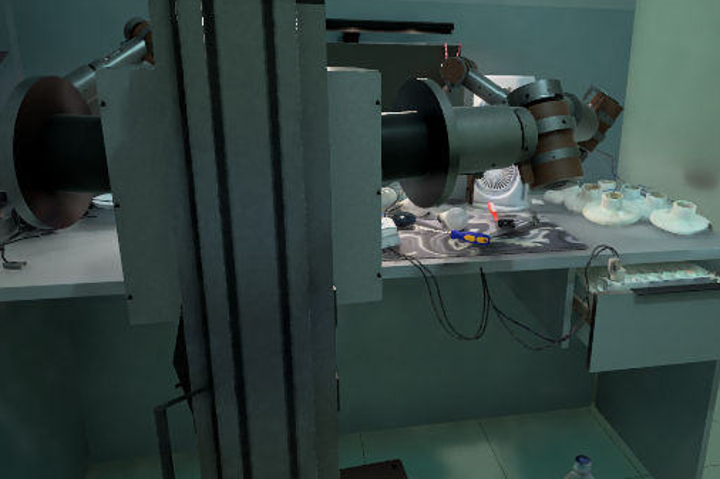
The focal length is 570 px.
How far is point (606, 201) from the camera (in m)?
1.414
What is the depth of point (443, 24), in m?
1.412
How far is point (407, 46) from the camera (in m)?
1.418
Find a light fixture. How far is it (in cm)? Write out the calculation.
Location: (599, 213)
Edges: (582, 208), (639, 208)
Size in pixels = 639 - 582 = 57 px
Physical size ~ 13.9 cm
Distance from the camera = focal length * physical size / size in pixels = 570 * 13.9 / 57 = 139.0 cm
